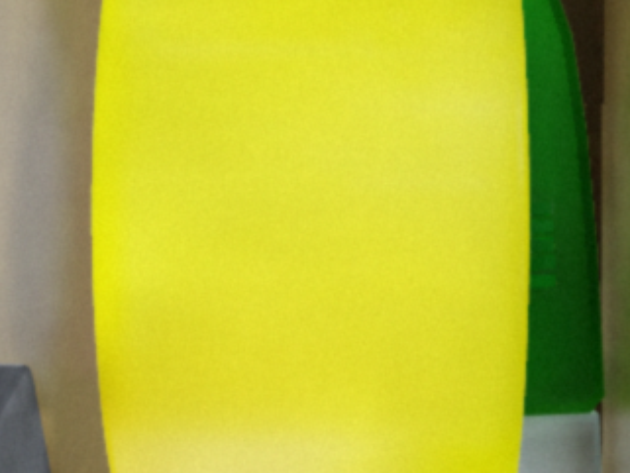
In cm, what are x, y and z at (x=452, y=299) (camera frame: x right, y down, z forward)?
(1.4, 0.7, 14.2)

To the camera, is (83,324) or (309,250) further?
(83,324)

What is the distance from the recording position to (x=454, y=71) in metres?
0.143

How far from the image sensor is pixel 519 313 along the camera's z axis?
14.3cm

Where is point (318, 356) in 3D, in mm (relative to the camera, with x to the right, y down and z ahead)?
(0, 13, 145)

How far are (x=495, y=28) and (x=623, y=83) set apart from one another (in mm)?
76

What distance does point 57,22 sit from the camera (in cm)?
18.7

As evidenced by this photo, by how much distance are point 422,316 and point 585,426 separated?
0.092 meters

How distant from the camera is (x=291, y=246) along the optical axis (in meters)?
0.142

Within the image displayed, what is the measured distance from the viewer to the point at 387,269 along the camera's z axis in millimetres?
142

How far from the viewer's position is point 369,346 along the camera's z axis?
5.68 inches

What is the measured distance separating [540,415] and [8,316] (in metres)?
0.099

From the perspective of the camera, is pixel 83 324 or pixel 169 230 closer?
pixel 169 230

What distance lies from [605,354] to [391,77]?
4.06 inches

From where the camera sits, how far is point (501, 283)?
14.2 cm

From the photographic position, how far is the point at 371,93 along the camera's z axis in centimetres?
14.2
